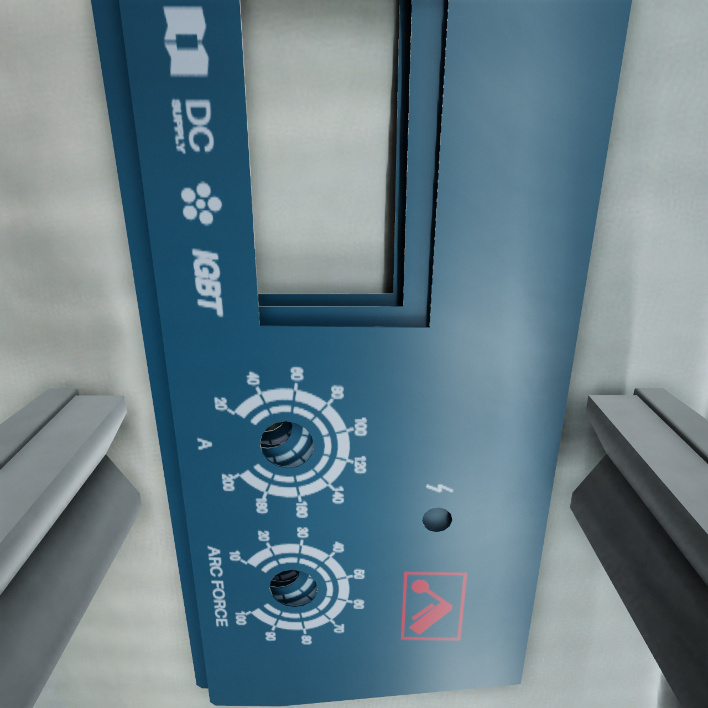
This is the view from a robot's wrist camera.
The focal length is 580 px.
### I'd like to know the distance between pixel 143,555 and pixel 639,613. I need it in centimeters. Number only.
8.8

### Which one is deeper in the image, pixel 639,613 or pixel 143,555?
pixel 143,555

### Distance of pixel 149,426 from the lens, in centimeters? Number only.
10.7

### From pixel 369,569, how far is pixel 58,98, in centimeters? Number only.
8.9

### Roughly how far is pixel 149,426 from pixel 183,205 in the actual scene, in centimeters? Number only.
4.5

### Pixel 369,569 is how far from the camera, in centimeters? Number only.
10.4

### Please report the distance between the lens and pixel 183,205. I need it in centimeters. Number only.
8.0

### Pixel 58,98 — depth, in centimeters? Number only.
8.0

